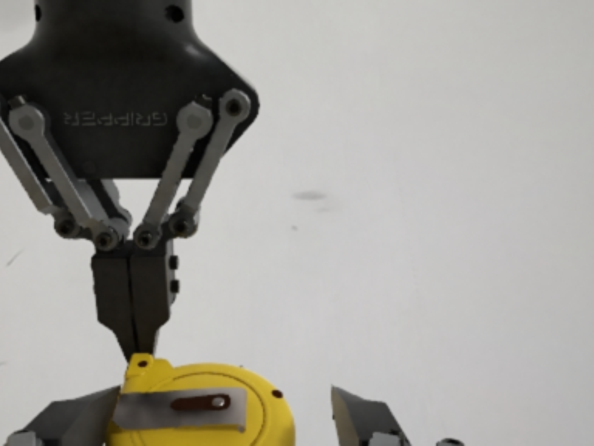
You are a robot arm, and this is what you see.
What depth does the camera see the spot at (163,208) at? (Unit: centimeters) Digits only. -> 16.6
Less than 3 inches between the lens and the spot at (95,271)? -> no
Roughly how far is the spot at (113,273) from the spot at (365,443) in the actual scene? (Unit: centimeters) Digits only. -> 10.4
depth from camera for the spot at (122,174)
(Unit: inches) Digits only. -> 6.6
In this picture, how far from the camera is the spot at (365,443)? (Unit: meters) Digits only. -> 0.130
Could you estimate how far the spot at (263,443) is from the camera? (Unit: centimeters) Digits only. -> 15.6
